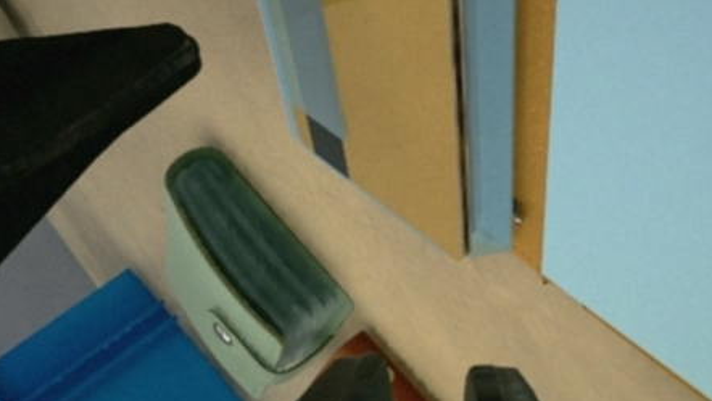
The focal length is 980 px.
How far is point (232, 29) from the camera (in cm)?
26.7
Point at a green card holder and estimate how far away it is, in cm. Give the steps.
Location: (255, 256)
Endpoints: (164, 192), (313, 362)
Size in the image = √((313 − 164)² + (362 − 192)²) = 226 px
Physical size ≈ 8.3 cm
Depth = focal length × physical size ÷ size in the image = 980 × 8.3 ÷ 226 = 36.0 cm
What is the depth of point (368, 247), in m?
0.295
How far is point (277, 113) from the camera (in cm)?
28.1
